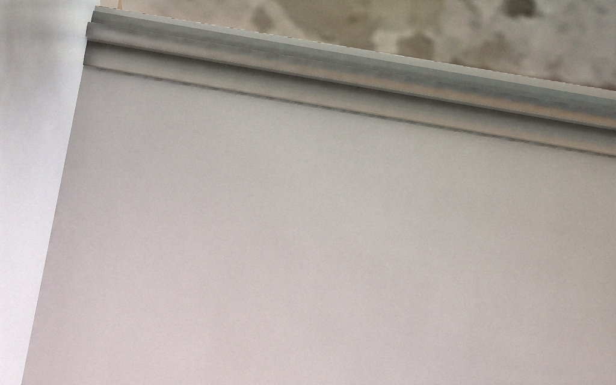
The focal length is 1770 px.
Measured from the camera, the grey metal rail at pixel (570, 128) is 425 millimeters away.
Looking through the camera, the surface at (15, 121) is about 329 millimeters away.
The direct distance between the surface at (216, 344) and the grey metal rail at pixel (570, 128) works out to 100 millimeters.
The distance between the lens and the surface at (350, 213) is 419 millimeters.
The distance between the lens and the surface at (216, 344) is 408 millimeters.
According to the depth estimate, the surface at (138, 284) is 411 millimeters from the camera.
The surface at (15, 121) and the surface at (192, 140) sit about 96 millimeters from each other.
